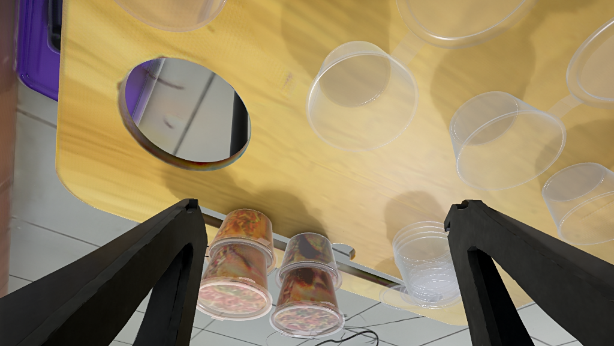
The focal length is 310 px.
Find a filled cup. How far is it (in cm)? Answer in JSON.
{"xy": [230, 291], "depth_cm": 19.9}
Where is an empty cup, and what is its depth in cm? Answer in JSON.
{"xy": [357, 102], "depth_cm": 17.7}
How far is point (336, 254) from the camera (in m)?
0.67
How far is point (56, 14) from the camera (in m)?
0.33
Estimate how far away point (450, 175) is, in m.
0.21
